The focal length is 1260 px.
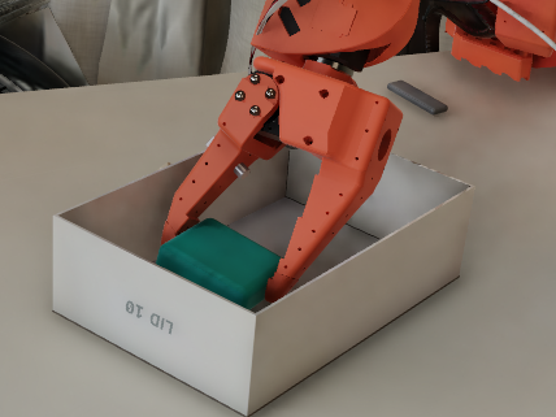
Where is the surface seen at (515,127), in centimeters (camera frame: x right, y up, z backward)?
(14.8, 5.0, -78.3)

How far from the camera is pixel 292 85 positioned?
1.777 feet

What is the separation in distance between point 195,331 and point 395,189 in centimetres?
15.7

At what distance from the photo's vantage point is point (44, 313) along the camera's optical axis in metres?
0.575

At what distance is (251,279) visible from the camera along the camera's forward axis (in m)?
0.549

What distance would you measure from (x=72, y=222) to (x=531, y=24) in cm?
34.1

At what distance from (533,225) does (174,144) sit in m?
0.210

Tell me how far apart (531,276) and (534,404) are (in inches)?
4.18

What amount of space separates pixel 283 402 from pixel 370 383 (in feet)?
0.135

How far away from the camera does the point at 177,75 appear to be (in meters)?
1.546

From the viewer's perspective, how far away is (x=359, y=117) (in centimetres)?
53.8

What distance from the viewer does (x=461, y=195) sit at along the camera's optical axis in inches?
23.36

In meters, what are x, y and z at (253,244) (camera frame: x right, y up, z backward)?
(-0.011, -0.017, -0.574)

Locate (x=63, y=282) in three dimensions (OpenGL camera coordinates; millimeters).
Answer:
(-96, -33, -564)

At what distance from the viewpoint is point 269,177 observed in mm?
663

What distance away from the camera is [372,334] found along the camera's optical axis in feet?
1.889

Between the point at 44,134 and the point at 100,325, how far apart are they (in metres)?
0.205

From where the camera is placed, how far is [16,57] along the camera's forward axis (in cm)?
121.8
